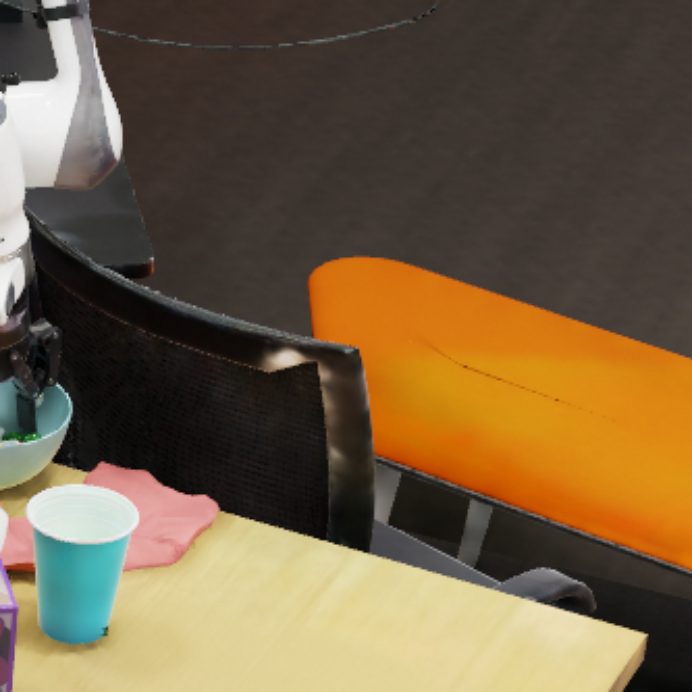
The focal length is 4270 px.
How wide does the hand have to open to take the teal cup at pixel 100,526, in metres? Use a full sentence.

The width across the teal cup at pixel 100,526 works out to 0.08m.

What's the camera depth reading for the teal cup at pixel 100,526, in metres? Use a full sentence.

In this image, the depth of the teal cup at pixel 100,526 is roughly 3.73m.

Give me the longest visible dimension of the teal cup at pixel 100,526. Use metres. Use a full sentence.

Based on the photo, the length of the teal cup at pixel 100,526 is estimated at 0.14m.

